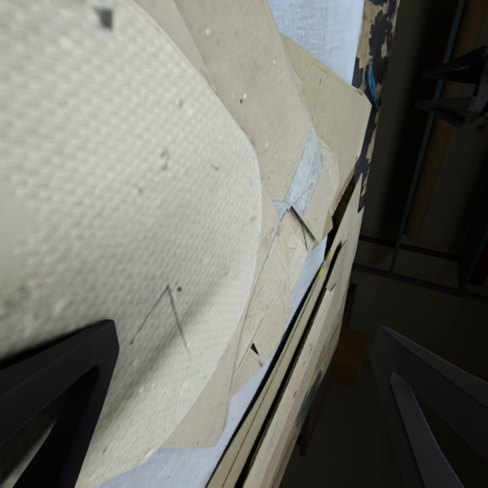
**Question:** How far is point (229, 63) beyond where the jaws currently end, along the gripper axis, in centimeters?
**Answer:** 7.3 cm

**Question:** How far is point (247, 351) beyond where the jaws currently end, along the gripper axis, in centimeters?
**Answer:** 10.0 cm

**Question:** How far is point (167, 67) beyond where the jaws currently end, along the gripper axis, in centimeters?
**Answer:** 2.6 cm

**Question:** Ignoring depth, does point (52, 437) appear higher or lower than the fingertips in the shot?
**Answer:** lower

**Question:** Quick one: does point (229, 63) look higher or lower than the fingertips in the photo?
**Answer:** higher

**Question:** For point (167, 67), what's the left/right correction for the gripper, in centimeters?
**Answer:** 2.4 cm to the left

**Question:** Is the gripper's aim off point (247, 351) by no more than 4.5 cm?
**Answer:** no

